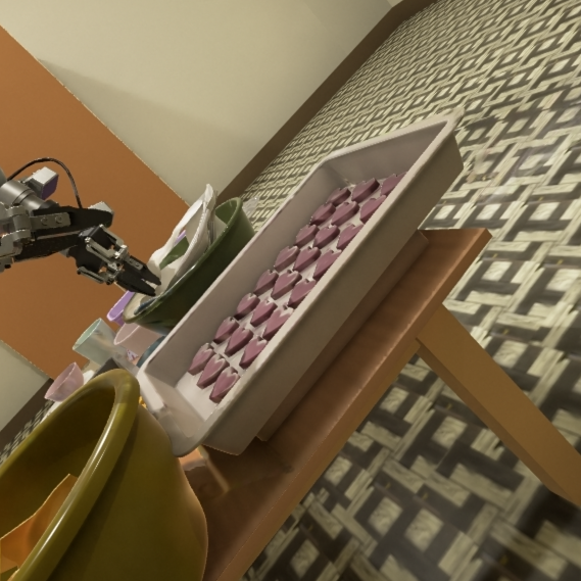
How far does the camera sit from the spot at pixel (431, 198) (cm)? 56.0 cm
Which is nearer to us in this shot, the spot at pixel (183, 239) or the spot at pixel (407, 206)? The spot at pixel (407, 206)
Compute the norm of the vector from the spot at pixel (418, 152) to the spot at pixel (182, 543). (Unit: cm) 45.8 cm
